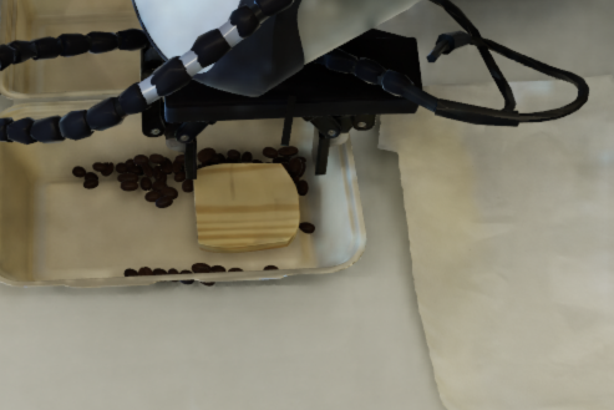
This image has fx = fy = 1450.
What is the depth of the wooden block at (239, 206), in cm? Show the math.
True size ≈ 6.7 cm
Edge pixels: (195, 210), (298, 203)
Size in pixels = sqrt((298 - 195)^2 + (210 - 203)^2) = 103 px
Distance = focal length * true size / size in pixels = 1450 * 6.7 / 103 = 94.3 cm
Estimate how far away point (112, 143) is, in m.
0.97
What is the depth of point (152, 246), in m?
0.94
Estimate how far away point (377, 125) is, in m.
1.01
